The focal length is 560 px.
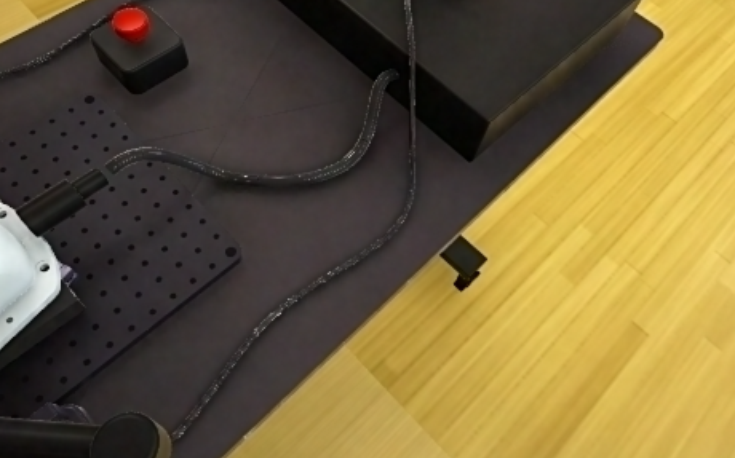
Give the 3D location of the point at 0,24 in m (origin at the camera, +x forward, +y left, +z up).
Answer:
(1.844, 1.212, 0.676)

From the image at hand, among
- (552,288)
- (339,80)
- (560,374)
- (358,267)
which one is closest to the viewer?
(358,267)

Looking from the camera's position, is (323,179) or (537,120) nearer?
(323,179)

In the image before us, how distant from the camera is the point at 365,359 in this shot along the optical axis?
146.8 centimetres

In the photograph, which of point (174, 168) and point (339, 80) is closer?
point (174, 168)

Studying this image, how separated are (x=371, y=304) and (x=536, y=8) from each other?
44.1 centimetres

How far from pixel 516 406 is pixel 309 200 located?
1.02m

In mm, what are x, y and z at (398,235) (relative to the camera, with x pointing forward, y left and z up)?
(669, -37, -7)

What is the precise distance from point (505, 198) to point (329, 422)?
84.6cm

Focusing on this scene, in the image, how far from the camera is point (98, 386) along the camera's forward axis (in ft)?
1.85

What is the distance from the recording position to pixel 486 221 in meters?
1.70

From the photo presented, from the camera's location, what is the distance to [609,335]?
157.4 centimetres

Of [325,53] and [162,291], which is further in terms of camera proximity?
[325,53]

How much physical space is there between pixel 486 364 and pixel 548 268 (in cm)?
35.7

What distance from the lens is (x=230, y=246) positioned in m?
0.63

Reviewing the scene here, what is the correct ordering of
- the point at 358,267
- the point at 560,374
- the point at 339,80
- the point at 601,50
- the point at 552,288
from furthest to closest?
the point at 552,288 > the point at 560,374 > the point at 601,50 > the point at 339,80 > the point at 358,267

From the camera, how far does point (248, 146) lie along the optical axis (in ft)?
2.31

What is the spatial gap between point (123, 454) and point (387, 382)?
125.7 centimetres

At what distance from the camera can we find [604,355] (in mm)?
1547

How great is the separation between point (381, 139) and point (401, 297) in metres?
0.89

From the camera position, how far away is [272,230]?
65.7cm

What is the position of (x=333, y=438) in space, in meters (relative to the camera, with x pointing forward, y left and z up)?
(1.373, 0.083, -0.504)

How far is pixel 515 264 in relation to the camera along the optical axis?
1645mm
